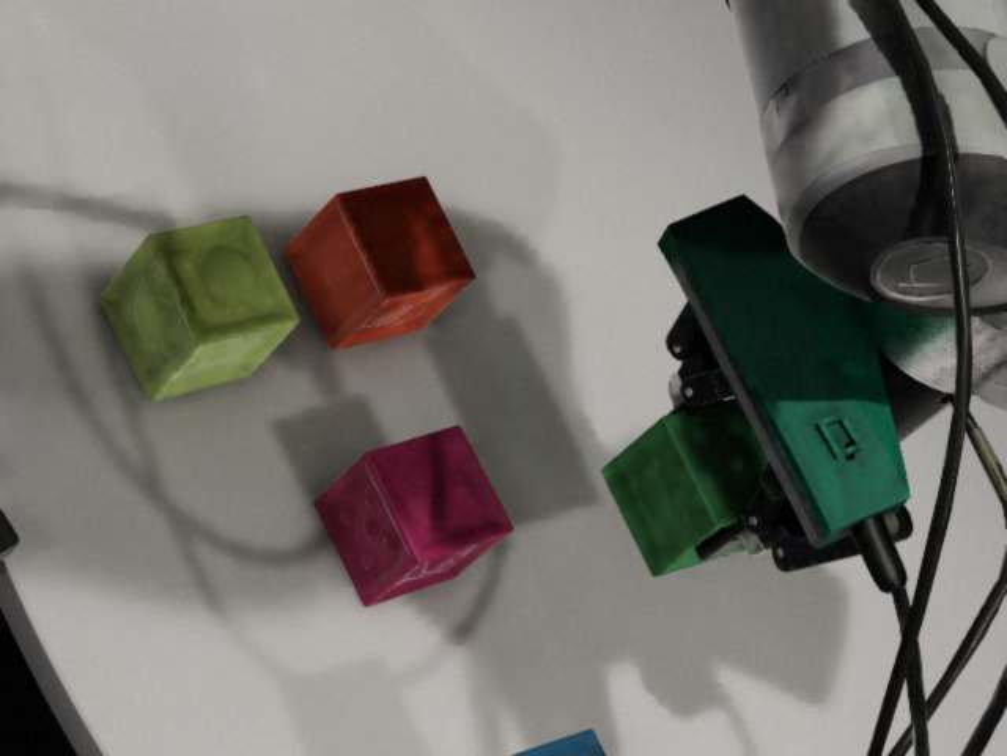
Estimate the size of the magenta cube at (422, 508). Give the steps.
Real span ≈ 7.3 cm
Opposite edges: (336, 551), (486, 477)
Span in the image = √((486 − 336)² + (551 − 477)²) = 167 px
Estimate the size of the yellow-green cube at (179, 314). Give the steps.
Real span ≈ 7.4 cm
Opposite edges: (121, 343), (275, 267)
Span in the image = √((275 − 121)² + (343 − 267)²) = 172 px
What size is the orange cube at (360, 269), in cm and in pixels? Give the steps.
Real span ≈ 7.3 cm
Opposite edges: (306, 296), (451, 226)
Span in the image = √((451 − 306)² + (296 − 226)²) = 161 px
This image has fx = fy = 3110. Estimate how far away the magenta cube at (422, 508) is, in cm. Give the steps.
Distance = focal length × real span ÷ span in the image = 3110 × 7.3 ÷ 167 = 135.9 cm
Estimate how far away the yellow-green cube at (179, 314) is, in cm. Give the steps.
Distance = focal length × real span ÷ span in the image = 3110 × 7.4 ÷ 172 = 133.8 cm
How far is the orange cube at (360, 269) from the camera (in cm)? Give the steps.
Distance = focal length × real span ÷ span in the image = 3110 × 7.3 ÷ 161 = 141.0 cm
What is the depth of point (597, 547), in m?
1.43
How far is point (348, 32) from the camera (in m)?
1.50
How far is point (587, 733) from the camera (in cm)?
123.9
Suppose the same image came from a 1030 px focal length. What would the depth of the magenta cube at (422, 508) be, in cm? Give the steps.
Distance = focal length × real span ÷ span in the image = 1030 × 7.3 ÷ 167 = 45.0 cm
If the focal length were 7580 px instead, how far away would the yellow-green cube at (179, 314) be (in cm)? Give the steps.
Distance = focal length × real span ÷ span in the image = 7580 × 7.4 ÷ 172 = 326.1 cm
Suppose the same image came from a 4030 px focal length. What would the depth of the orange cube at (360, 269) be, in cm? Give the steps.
Distance = focal length × real span ÷ span in the image = 4030 × 7.3 ÷ 161 = 182.7 cm
